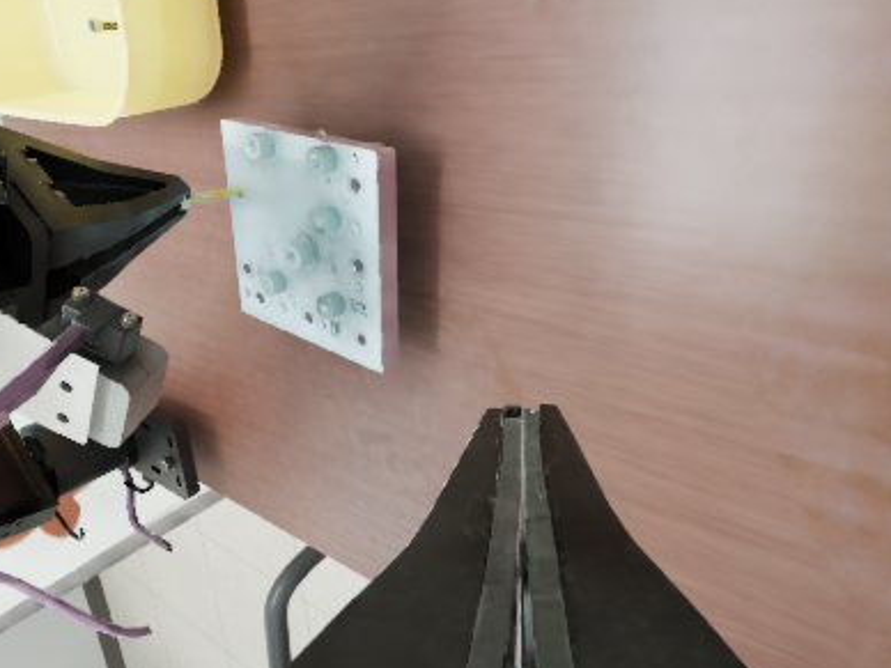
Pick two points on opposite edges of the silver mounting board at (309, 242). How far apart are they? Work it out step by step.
Physical size: about 11.1 cm
Endpoints: (308, 130), (311, 341)
Apparent size = sqrt((311 - 308)^2 + (341 - 130)^2) = 211 px
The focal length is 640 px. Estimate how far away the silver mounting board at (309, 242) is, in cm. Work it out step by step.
Distance from the camera = focal length * physical size / apparent size = 640 * 11.1 / 211 = 33.7 cm
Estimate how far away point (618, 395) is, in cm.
28.2
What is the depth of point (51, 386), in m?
0.226
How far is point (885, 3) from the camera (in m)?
0.189
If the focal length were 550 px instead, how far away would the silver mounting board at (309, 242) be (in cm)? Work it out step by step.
Distance from the camera = focal length * physical size / apparent size = 550 * 11.1 / 211 = 28.9 cm
